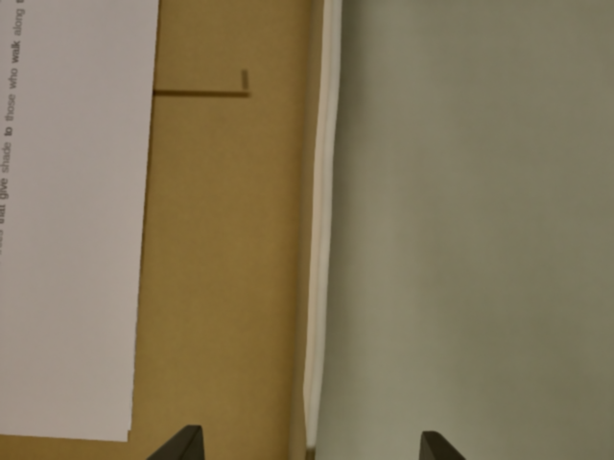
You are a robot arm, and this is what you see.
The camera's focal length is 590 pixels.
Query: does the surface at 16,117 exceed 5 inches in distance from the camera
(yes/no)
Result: yes
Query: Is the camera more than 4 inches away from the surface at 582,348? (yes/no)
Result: yes
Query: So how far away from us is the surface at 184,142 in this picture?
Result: 8 inches
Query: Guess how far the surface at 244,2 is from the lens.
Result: 8 inches
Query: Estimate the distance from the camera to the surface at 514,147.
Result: 8 inches
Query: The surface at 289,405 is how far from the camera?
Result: 7 inches
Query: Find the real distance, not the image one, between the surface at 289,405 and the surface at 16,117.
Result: 5 inches
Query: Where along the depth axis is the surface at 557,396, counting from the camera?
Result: 8 inches
